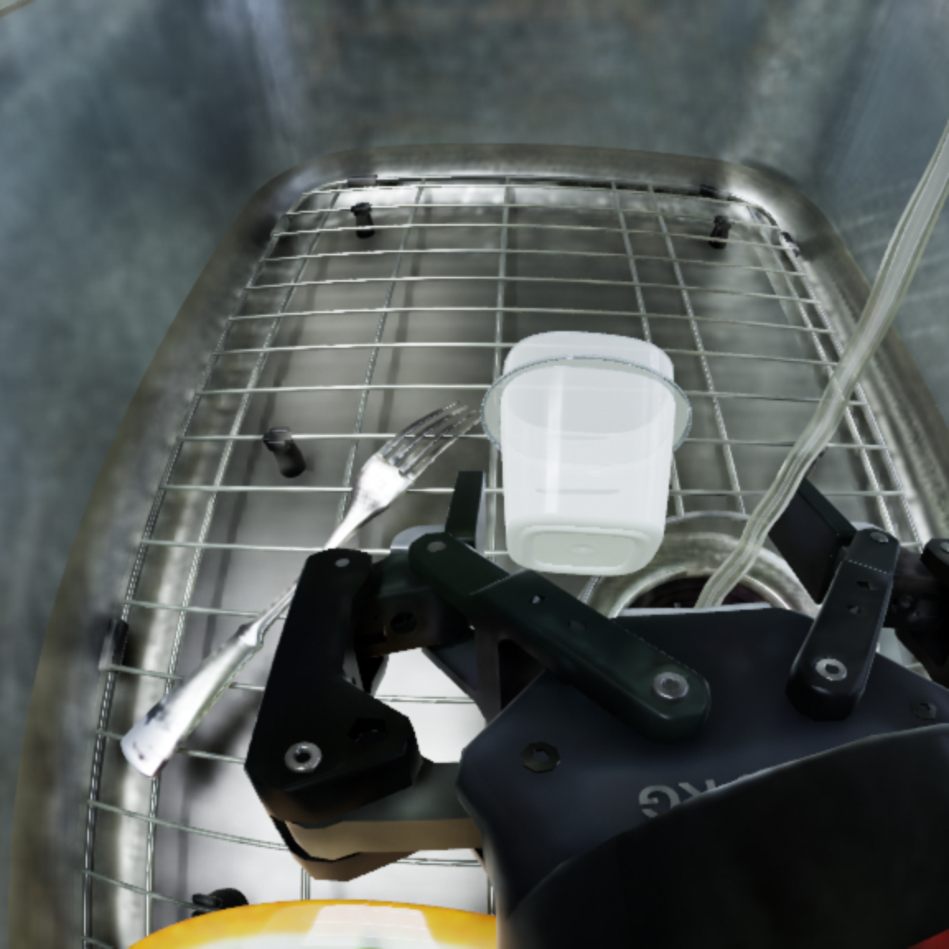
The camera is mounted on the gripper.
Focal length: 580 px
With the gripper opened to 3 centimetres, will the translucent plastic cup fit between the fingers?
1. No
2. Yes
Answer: 1.
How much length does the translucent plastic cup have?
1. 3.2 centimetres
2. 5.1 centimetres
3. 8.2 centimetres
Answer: 3.
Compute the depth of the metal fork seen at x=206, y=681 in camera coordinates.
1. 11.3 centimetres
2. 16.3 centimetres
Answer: 2.
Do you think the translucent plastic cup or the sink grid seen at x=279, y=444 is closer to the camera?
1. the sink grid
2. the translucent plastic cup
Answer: 2.
